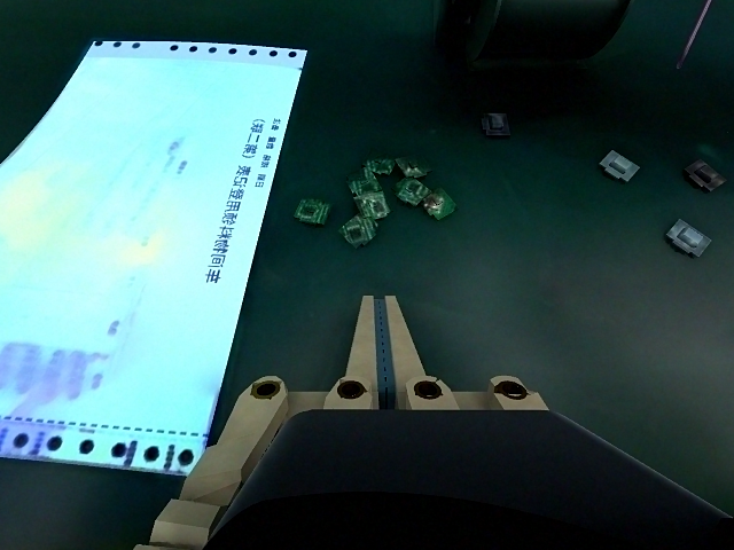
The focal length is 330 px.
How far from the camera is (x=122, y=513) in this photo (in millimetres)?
118

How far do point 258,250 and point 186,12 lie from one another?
0.631ft

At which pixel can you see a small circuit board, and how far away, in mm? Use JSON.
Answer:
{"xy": [375, 204], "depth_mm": 163}

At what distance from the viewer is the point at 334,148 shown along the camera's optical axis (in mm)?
180

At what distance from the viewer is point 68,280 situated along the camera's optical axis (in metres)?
0.15

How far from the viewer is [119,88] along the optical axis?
7.67 inches

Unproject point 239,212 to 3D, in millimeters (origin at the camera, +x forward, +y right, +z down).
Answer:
(163, -63, -31)

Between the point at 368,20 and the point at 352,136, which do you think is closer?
the point at 352,136

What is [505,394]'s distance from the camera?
70 millimetres

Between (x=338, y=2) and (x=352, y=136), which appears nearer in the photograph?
(x=352, y=136)

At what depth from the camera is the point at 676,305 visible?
14.7 cm

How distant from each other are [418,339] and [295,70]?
0.575 feet

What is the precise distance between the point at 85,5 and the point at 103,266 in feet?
0.69

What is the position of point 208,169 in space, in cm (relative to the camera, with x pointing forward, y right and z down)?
(17.3, -8.3, -5.5)

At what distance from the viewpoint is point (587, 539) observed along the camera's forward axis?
0.03 meters

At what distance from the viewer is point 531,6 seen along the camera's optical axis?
0.16 meters

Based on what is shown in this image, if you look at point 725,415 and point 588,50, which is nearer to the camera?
point 725,415

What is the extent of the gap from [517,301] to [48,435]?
19.4 centimetres
